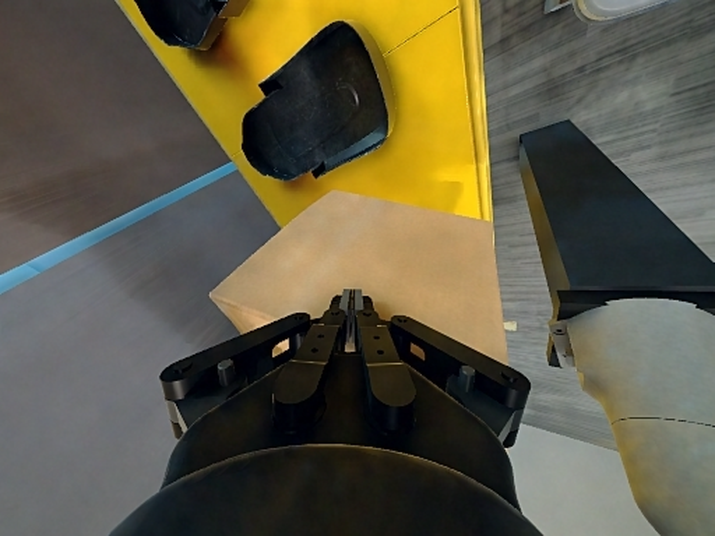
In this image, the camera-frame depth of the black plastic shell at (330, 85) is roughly 30.3 centimetres.
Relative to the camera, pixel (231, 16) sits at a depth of 27.3 centimetres.
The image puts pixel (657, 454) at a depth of 20.5 centimetres.
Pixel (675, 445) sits 19.9 centimetres from the camera.
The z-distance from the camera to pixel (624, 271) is 30.7 centimetres.
